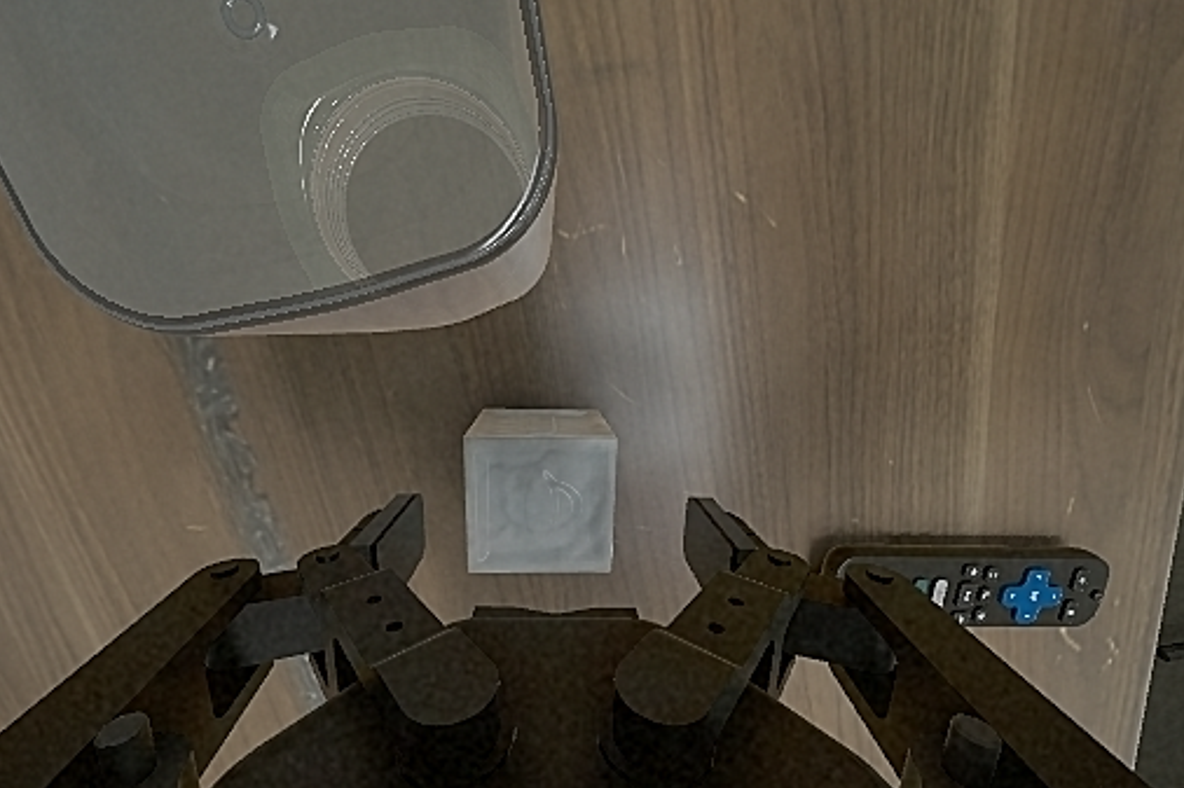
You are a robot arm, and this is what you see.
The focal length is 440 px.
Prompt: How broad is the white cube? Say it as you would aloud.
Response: fifty-three millimetres

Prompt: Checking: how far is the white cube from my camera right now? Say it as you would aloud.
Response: one hundred fifty-nine millimetres

